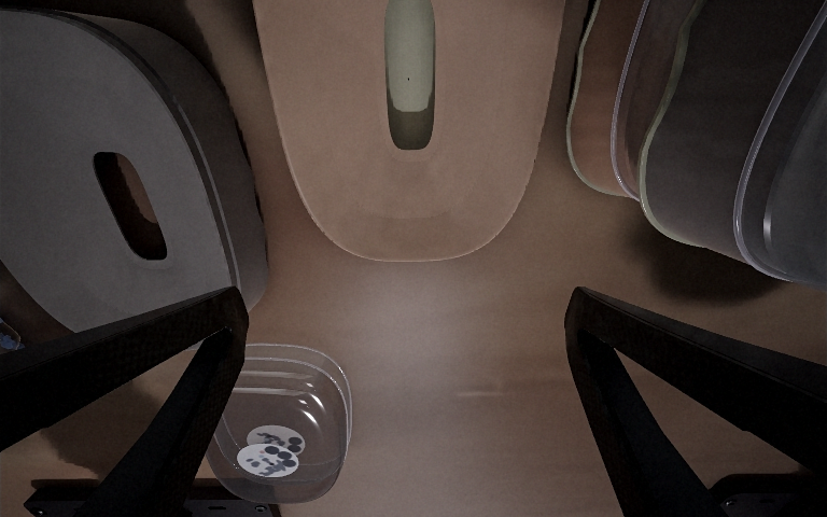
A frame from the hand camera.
Compute the x-y correction (end-effector frame, no approach) needed to point the gripper at the peach oval container seen at (x=379, y=215).
Answer:
Left: 0.011 m; up: 0.009 m
How much approach distance remains between the fingertips and the peach oval container seen at (x=379, y=215)?
Answer:
About 0.048 m
If I want the fingers aimed exactly at point (x=244, y=11), how do I shift them without going forward?
Answer:
Left: 0.060 m; up: 0.080 m
